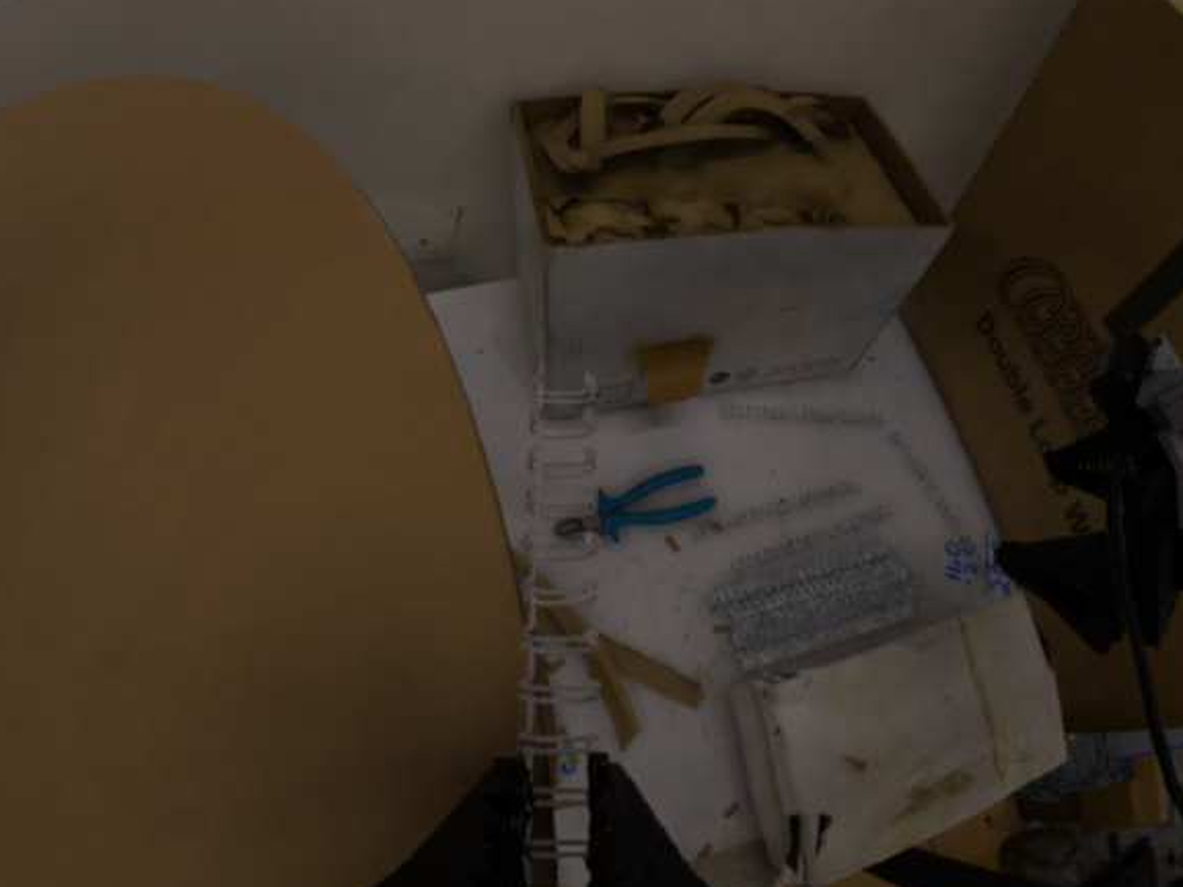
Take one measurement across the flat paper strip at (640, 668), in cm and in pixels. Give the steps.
Actual size ≈ 9.1 cm
Opposite edges: (605, 650), (701, 699)
Size in the image = sqrt((701 - 605)^2 + (699 - 650)^2) = 108 px
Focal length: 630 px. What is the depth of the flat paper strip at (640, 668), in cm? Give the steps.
Distance from the camera = focal length * actual size / size in the image = 630 * 9.1 / 108 = 53.1 cm
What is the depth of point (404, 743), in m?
0.10
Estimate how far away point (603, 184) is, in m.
0.41
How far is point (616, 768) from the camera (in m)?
0.08
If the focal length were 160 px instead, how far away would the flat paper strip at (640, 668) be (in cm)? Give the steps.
Distance from the camera = focal length * actual size / size in the image = 160 * 9.1 / 108 = 13.5 cm
